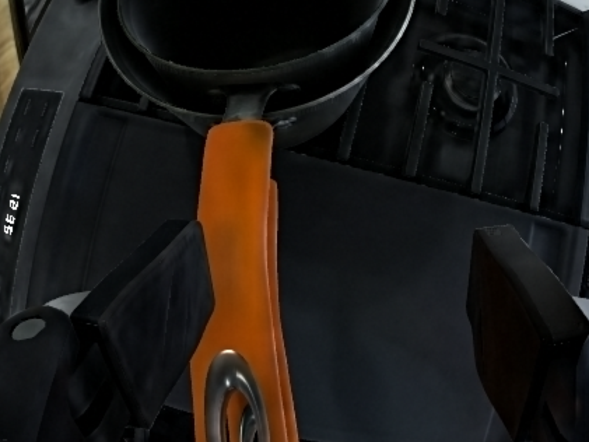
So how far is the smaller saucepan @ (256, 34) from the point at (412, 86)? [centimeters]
Around 16.3 cm.

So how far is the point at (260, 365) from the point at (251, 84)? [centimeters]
Around 14.1 cm.

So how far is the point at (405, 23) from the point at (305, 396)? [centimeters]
Around 28.1 cm.

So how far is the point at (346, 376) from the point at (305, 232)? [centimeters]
Around 12.1 cm.

